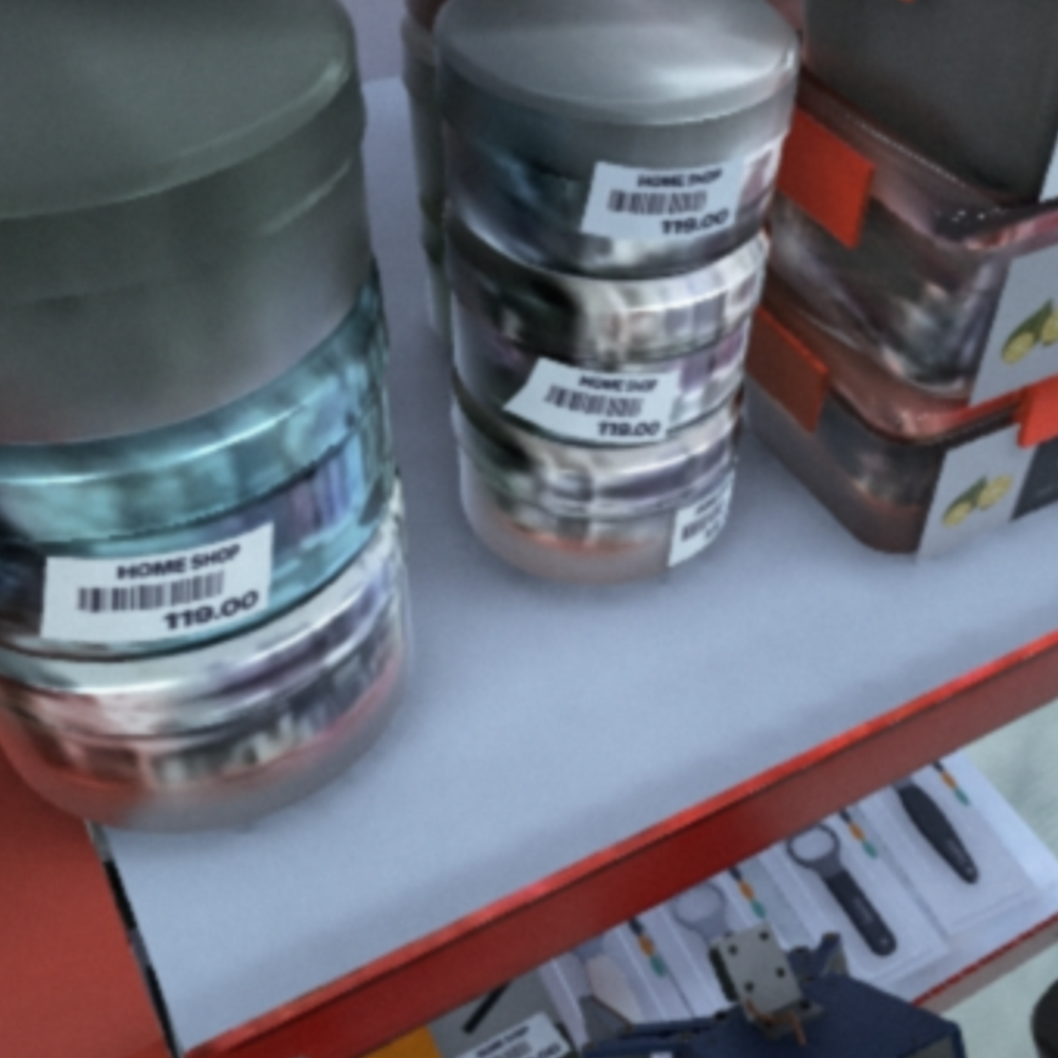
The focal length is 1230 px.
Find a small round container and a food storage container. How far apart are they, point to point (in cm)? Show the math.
Small round container: pixel (627, 185), depth ~ 33.1 cm
Food storage container: pixel (925, 297), depth ~ 39.6 cm
Difference in the image plane ~ 9.8 cm
Depth difference = 39.6 - 33.1 = 6.5 cm
Straight-line distance = sqrt(difference in the image plane**2 + depth difference**2) = sqrt(9.8**2 + 6.5**2) = 11.8 cm
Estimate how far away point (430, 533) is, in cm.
47.7
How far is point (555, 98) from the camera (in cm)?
32.1
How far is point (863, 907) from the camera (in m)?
0.730
